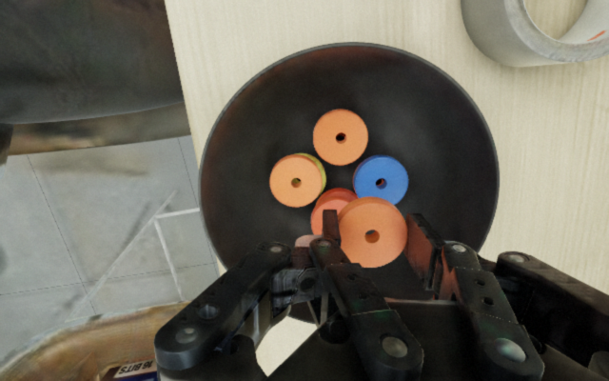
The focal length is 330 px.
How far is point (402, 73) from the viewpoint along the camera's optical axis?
195 millimetres

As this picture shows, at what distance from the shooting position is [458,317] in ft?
0.30

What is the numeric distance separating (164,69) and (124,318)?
45.1 centimetres

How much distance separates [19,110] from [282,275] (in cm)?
39.0

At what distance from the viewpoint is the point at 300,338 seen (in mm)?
300

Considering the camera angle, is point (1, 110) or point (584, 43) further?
point (1, 110)

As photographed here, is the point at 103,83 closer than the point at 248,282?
No

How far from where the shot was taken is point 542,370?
2.65 inches

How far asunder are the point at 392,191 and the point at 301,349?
0.17 m

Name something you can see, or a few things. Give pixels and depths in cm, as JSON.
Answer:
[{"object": "orange ring", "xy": [331, 119], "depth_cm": 21.6}, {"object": "blue ring", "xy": [370, 169], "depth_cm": 22.7}, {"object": "brown seat", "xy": [79, 334], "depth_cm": 60.1}]

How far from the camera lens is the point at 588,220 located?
0.26m

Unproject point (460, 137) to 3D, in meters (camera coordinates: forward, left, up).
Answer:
(0.204, -0.096, 0.033)

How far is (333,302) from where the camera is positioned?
4.02 inches

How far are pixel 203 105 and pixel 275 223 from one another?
10.1 cm

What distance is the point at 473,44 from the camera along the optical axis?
22.4 centimetres

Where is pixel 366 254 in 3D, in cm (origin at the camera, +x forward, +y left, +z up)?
(17.0, -3.2, -3.3)

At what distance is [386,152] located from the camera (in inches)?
9.63

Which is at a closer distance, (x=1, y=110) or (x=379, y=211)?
(x=379, y=211)
